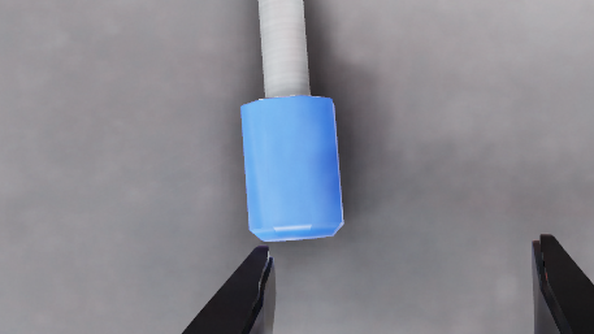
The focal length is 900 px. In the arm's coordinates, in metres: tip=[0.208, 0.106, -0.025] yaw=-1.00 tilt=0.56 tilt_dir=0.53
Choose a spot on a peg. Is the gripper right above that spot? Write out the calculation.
Peg: at (293, 147)
Going straight down, the gripper lands at: (397, 238)
Error right in the picture ≈ -0.018 m
Error up in the picture ≈ 0.019 m
Picture right, in the arm's axes = (cos(yaw), sin(yaw)) = (cos(-1.00), sin(-1.00)) = (0.540, -0.841)
Picture up, in the arm's axes = (-sin(yaw), cos(yaw)) = (0.841, 0.540)
Move = error right * picture right + error up * picture up = -0.018 * (0.540, -0.841) + 0.019 * (0.841, 0.540) = (0.006, 0.025) m
Target = tip + move = (0.208, 0.106) + (0.006, 0.025) = (0.214, 0.131) m
Distance to move = sqrt(0.006^2 + 0.025^2) = 0.026 m
Lined up (within 0.02 m)? 0.026 >= 0.02, so no
